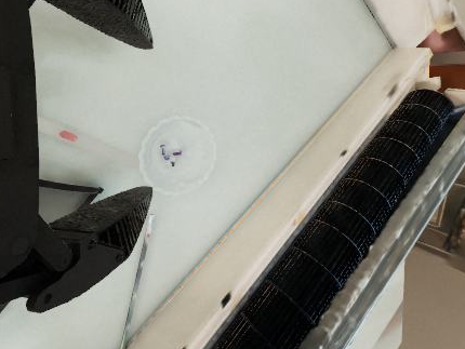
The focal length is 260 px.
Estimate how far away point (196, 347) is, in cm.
27.2
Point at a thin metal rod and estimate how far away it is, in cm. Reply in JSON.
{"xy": [144, 246], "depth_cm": 28.5}
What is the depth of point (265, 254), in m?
0.313
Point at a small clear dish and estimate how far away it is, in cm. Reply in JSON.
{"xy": [190, 168], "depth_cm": 30.2}
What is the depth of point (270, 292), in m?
0.338
